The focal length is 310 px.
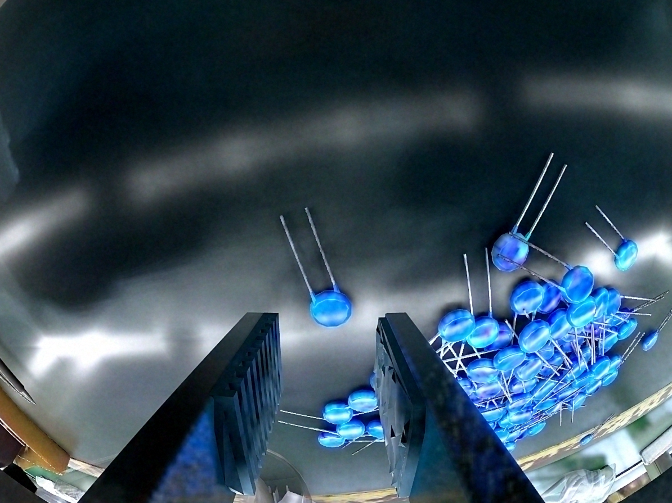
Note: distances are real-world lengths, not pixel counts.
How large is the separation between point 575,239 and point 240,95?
0.114 meters

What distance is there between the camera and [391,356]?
0.060 m

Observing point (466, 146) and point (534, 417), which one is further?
point (534, 417)

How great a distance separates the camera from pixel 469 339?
0.326ft

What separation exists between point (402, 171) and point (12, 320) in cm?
21.8

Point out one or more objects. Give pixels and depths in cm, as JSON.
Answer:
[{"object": "brown cardboard tray", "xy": [45, 458], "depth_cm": 17.4}, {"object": "blue component", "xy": [334, 301], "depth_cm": 9.1}]

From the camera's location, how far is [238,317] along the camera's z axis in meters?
0.101

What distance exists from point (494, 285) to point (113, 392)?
0.189 metres

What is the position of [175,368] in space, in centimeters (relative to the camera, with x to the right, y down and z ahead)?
(-6.8, 5.0, 11.5)

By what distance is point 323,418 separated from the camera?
4.90 inches

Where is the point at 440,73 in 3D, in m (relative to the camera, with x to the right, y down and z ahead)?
(0.026, -0.044, 0.066)

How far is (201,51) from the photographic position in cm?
6.3

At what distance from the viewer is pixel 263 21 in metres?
0.060

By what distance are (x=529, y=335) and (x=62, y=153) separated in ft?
0.540

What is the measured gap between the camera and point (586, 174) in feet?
0.250

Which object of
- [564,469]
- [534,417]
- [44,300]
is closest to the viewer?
[44,300]

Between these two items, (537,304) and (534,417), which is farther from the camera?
(534,417)

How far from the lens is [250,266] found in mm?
92
